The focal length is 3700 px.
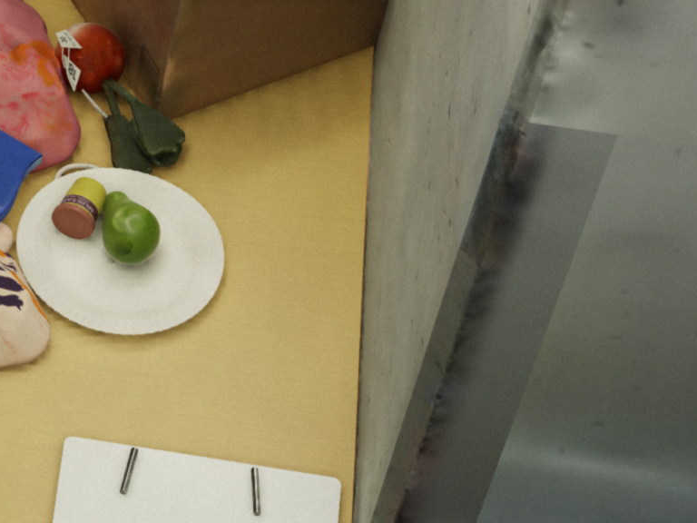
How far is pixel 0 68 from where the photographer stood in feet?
13.54

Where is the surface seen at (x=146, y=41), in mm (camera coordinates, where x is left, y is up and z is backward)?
(227, 247, -4147)

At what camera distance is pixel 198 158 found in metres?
4.19

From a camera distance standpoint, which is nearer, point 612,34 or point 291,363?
point 612,34

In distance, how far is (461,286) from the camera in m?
3.46

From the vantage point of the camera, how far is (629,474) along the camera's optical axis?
144.97 inches

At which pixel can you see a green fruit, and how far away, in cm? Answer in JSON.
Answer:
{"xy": [128, 241], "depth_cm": 403.8}

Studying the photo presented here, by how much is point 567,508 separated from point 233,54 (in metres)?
0.74

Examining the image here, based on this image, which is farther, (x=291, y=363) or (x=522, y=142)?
(x=291, y=363)

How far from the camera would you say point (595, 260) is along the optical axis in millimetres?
3404

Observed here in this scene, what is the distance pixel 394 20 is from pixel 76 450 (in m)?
0.64

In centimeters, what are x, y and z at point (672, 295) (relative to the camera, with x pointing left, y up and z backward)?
(-30.2, -3.2, -344.3)

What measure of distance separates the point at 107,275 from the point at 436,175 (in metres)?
0.55

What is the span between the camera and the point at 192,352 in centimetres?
402.8

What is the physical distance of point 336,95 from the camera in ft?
14.04

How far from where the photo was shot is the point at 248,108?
424.7 cm

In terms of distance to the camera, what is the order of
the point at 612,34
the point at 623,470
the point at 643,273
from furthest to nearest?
1. the point at 623,470
2. the point at 643,273
3. the point at 612,34

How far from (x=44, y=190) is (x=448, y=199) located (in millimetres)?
706
